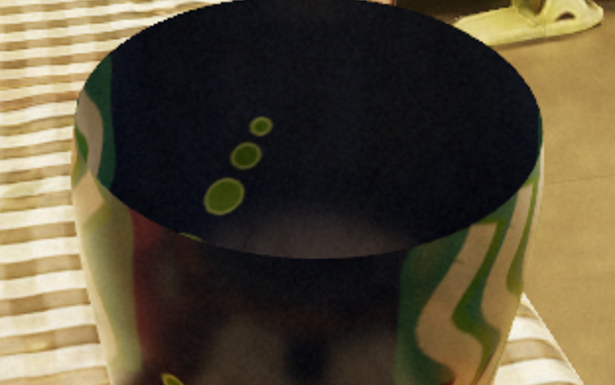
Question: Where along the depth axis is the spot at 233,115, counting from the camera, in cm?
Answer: 19.7 centimeters

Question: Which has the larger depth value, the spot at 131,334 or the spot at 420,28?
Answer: The spot at 420,28

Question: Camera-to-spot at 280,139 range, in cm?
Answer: 20.2 centimeters

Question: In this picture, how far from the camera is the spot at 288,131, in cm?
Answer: 20.1 centimeters

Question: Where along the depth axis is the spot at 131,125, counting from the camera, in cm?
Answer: 18.2 centimeters

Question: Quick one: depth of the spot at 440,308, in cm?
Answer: 14.1 centimeters

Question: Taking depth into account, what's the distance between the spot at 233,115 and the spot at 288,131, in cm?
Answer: 1.1 centimeters

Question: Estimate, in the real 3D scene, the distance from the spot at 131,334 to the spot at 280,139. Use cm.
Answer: 6.2 centimeters

